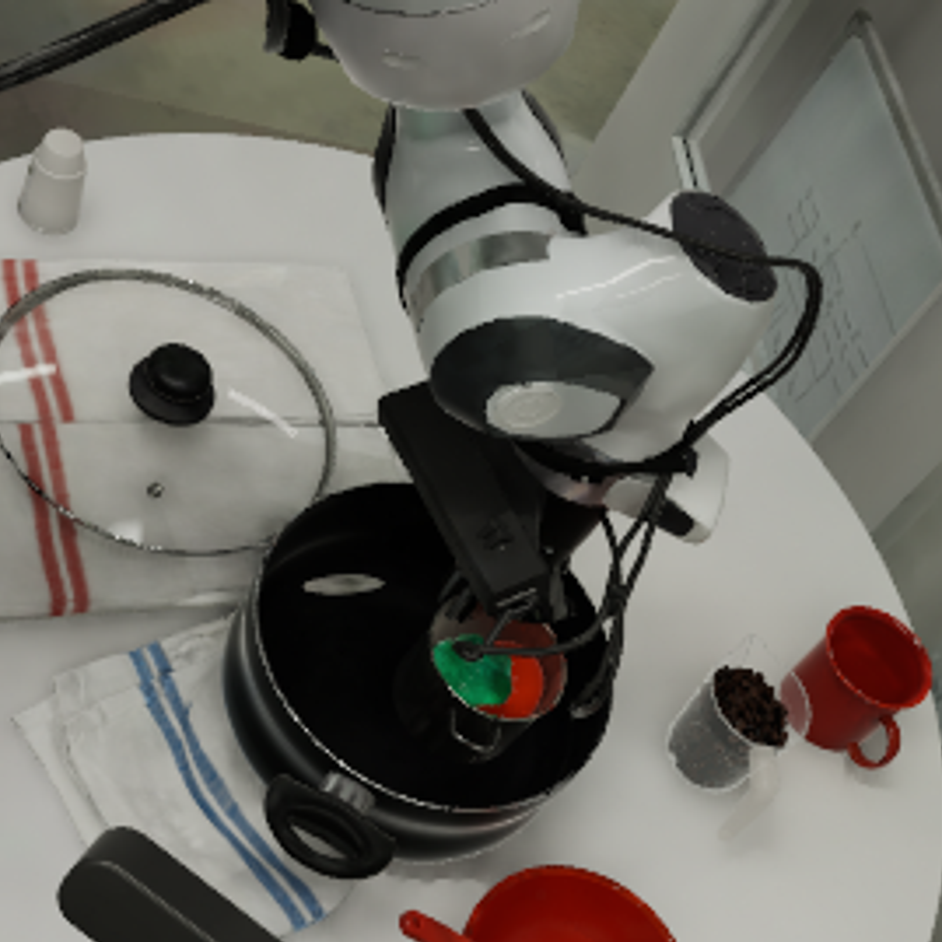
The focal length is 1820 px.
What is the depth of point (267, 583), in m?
1.206
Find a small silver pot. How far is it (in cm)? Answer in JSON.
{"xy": [453, 726], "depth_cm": 109.8}
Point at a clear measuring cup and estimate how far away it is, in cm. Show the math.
Position in the image: (688, 744)
Edge pixels: (692, 783), (797, 678)
Size in pixels = √((797 − 692)² + (783 − 678)²) = 148 px
Physical size ≈ 10.7 cm
Distance from the camera = focal length × physical size ÷ size in pixels = 1820 × 10.7 ÷ 148 = 131.6 cm
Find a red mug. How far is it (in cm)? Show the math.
Position in the image: (884, 681)
Edge pixels: (825, 748), (891, 616)
Size in pixels = √((891 − 825)² + (748 − 616)²) = 148 px
Physical size ≈ 11.2 cm
Distance from the camera = focal length × physical size ÷ size in pixels = 1820 × 11.2 ÷ 148 = 137.7 cm
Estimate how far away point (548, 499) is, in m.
1.009
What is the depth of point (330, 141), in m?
2.541
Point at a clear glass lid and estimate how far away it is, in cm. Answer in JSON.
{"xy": [134, 407], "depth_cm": 122.5}
